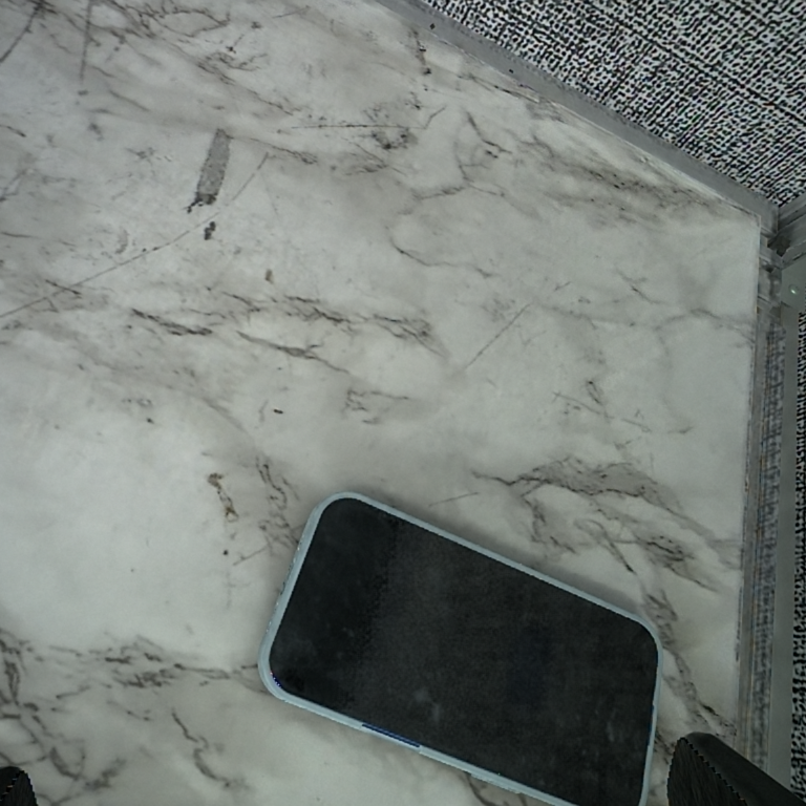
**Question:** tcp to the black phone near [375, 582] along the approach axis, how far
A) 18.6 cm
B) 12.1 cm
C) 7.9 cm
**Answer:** B

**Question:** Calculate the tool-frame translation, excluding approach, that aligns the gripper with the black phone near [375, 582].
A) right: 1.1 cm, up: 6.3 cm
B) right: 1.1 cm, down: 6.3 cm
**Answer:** B

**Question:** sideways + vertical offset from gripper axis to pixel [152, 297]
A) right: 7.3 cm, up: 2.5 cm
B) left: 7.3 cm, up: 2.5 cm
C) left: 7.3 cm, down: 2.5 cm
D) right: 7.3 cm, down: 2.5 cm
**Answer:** B

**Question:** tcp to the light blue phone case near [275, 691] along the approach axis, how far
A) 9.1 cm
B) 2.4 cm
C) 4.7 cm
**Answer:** A

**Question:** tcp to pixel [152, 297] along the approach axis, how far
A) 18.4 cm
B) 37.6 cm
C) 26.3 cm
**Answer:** A

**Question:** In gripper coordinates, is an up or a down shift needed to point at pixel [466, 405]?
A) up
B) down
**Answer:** B

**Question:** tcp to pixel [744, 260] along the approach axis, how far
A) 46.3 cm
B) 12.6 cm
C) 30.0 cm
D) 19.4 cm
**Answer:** C

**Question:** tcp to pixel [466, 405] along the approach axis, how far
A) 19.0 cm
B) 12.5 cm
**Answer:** A

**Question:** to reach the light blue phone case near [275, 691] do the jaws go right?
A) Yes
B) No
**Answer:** B

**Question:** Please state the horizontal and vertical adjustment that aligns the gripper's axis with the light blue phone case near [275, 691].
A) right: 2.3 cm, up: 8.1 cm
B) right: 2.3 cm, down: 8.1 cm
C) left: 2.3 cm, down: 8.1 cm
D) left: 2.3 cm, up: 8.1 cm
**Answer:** C

